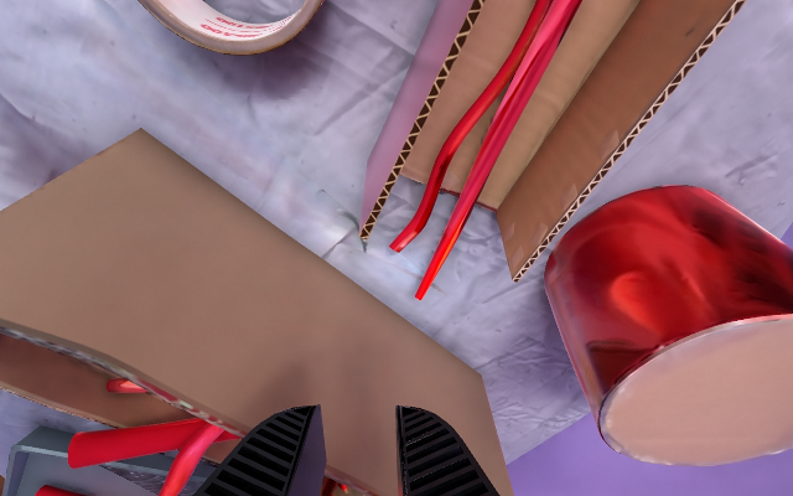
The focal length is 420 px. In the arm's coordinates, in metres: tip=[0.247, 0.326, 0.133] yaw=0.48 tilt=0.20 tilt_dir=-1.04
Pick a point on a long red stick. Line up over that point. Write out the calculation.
Long red stick: at (507, 114)
Where the gripper would land: (376, 168)
Gap right in the image ≈ 0.070 m
Gap up in the image ≈ 0.040 m
Image right, in the arm's axes = (cos(yaw), sin(yaw)) = (cos(0.48), sin(0.48)) = (0.887, 0.462)
Image up, in the arm's axes = (-sin(yaw), cos(yaw)) = (-0.462, 0.887)
Move = gap right × image right + gap up × image up = 0.070 × (0.887, 0.462) + 0.040 × (-0.462, 0.887) = (0.044, 0.068) m
Target = tip + move = (0.247, 0.326) + (0.044, 0.068) = (0.291, 0.394) m
Distance to move = √(0.044² + 0.068²) = 0.081 m
Lined up before moving (within 0.02 m)? 0.081 ≥ 0.02, so no
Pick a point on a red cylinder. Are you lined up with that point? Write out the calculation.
Red cylinder: at (663, 362)
Where the gripper would land: (376, 168)
Gap right in the image ≈ 0.140 m
Gap up in the image ≈ -0.050 m
Image right, in the arm's axes = (cos(yaw), sin(yaw)) = (cos(0.48), sin(0.48)) = (0.887, 0.462)
Image up, in the arm's axes = (-sin(yaw), cos(yaw)) = (-0.462, 0.887)
Move = gap right × image right + gap up × image up = 0.140 × (0.887, 0.462) + (-0.050) × (-0.462, 0.887) = (0.147, 0.020) m
Target = tip + move = (0.247, 0.326) + (0.147, 0.020) = (0.394, 0.346) m
Distance to move = √(0.147² + 0.020²) = 0.148 m
Lined up (within 0.02 m)? 0.148 ≥ 0.02, so no
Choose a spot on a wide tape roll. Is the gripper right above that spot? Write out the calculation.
Wide tape roll: at (205, 20)
Where the gripper would land: (376, 168)
Gap right in the image ≈ -0.074 m
Gap up in the image ≈ 0.084 m
Image right, in the arm's axes = (cos(yaw), sin(yaw)) = (cos(0.48), sin(0.48)) = (0.887, 0.462)
Image up, in the arm's axes = (-sin(yaw), cos(yaw)) = (-0.462, 0.887)
Move = gap right × image right + gap up × image up = -0.074 × (0.887, 0.462) + 0.084 × (-0.462, 0.887) = (-0.104, 0.040) m
Target = tip + move = (0.247, 0.326) + (-0.104, 0.040) = (0.143, 0.366) m
Distance to move = √((-0.104)² + 0.040²) = 0.111 m
Lined up (within 0.02 m)? 0.111 ≥ 0.02, so no
